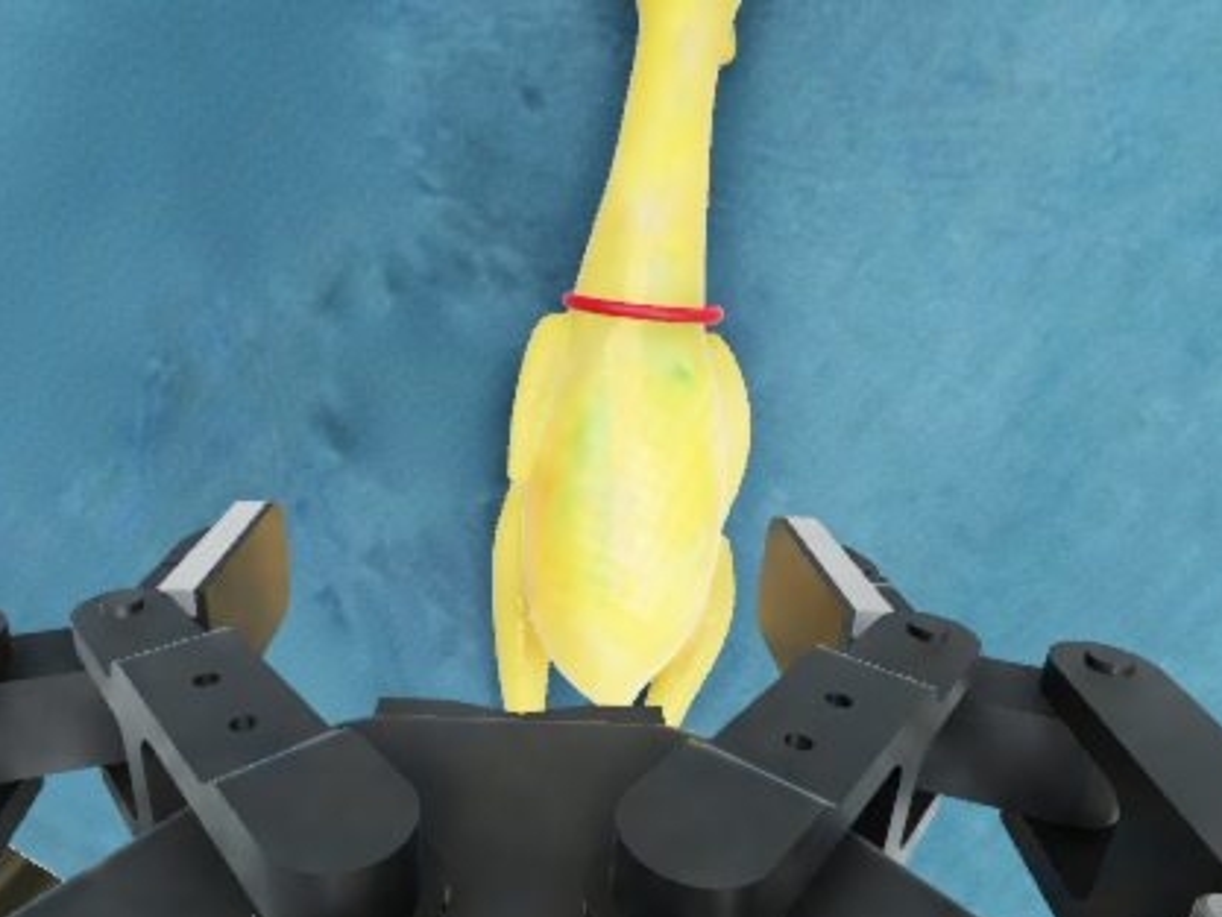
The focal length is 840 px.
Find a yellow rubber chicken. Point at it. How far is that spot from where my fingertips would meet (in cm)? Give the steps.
Where the fingertips would meet: pixel (523, 546), depth ≈ 15.6 cm
Yellow rubber chicken: pixel (649, 596), depth ≈ 24.0 cm
Forward = object depth − fingertip depth = 24.0 − 15.6 = 8.4 cm
Right of the fingertips ≈ 3.7 cm
Down from the fingertips ≈ 1.6 cm
Distance = √(forward² + right² + down²) = √(8.4² + 3.7² + 1.6²) = 9.3 cm
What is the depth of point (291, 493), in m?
0.303
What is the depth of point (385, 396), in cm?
29.0
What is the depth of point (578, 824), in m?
0.073
